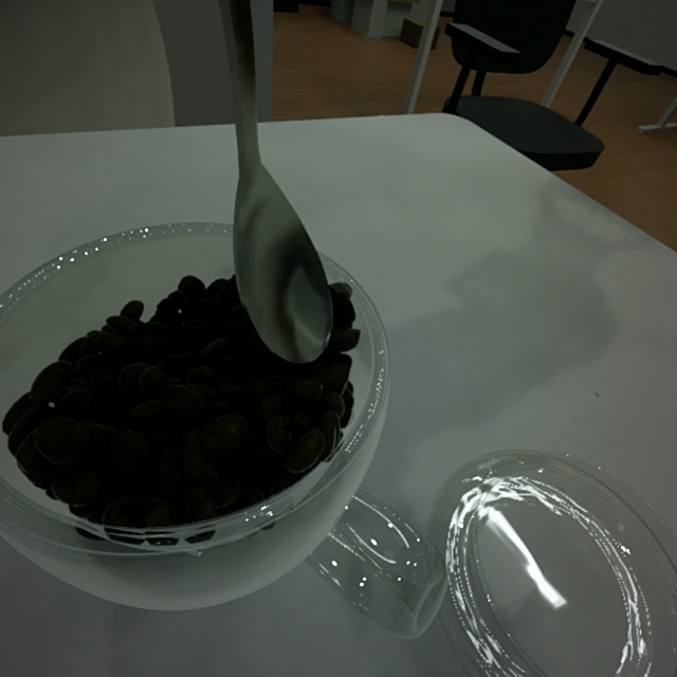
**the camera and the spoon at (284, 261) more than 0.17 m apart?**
no

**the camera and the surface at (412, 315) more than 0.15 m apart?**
yes

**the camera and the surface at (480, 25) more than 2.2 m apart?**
no

